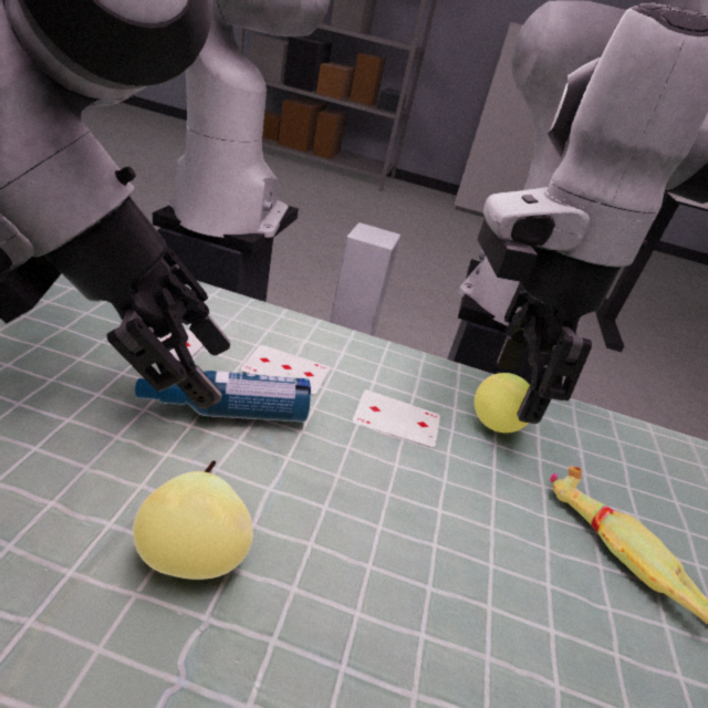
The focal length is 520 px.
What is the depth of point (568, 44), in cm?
56.9
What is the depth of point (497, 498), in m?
0.476
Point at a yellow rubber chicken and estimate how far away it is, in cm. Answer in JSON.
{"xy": [624, 543], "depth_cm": 43.0}
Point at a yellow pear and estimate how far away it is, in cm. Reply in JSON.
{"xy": [195, 540], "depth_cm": 31.9}
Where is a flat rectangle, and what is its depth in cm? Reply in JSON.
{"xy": [386, 417], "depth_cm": 53.5}
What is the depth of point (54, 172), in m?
0.330
